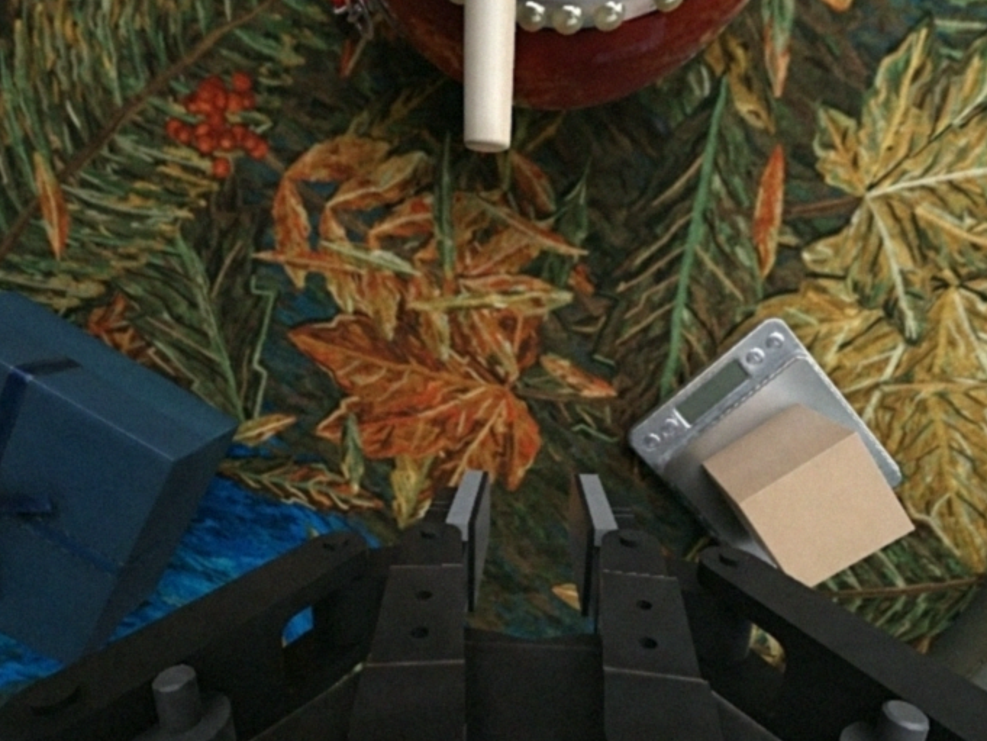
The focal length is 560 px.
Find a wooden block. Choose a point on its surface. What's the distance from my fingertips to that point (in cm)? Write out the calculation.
Where the fingertips would meet: pixel (530, 515), depth ≈ 15.3 cm
Wooden block: pixel (832, 477), depth ≈ 25.8 cm
Forward = object depth − fingertip depth = 25.8 − 15.3 = 10.5 cm
Right of the fingertips ≈ 14.4 cm
Down from the fingertips ≈ -0.3 cm
Straight-line distance = √(forward² + right² + down²) = √(10.5² + 14.4² + (-0.3)²) = 17.8 cm
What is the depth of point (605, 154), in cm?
29.1
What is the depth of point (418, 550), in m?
0.108
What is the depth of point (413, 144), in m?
0.294
